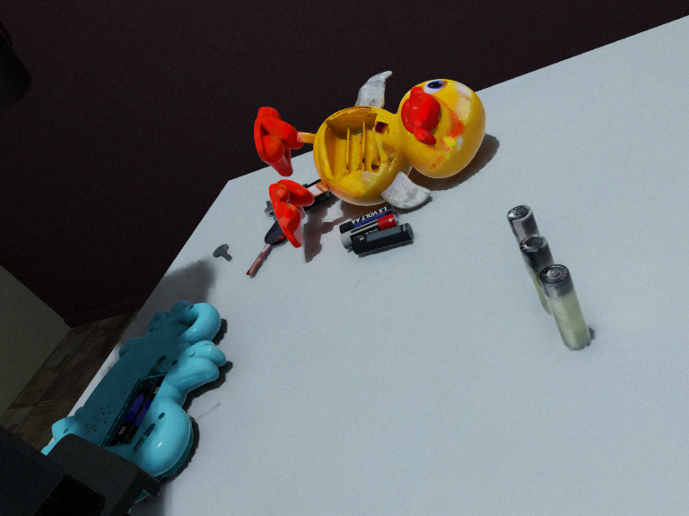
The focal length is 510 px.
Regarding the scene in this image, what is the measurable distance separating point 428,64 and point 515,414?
1.503 metres

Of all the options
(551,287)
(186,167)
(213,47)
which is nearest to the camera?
(551,287)

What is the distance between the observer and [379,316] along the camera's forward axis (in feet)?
1.167

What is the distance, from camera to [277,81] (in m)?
1.717

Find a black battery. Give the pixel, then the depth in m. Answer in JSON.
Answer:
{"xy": [372, 238], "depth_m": 0.407}

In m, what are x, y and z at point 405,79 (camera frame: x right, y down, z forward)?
(0.195, -0.569, 1.629)

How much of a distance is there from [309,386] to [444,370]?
0.308 feet

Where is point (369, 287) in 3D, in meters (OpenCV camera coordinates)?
(0.019, 0.022, 0.385)

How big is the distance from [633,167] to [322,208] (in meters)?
0.277

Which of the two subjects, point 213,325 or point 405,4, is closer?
point 213,325

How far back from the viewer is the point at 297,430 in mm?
314

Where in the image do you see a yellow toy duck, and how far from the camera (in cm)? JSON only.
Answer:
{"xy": [448, 133], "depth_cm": 40.3}

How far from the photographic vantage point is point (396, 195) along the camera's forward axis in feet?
1.416

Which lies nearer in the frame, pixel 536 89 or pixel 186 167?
pixel 536 89

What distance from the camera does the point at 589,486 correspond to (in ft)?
0.703

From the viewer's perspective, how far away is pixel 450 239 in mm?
381

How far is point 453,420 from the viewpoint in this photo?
10.55 inches

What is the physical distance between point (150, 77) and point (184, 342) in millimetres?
1656

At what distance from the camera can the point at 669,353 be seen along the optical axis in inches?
9.44
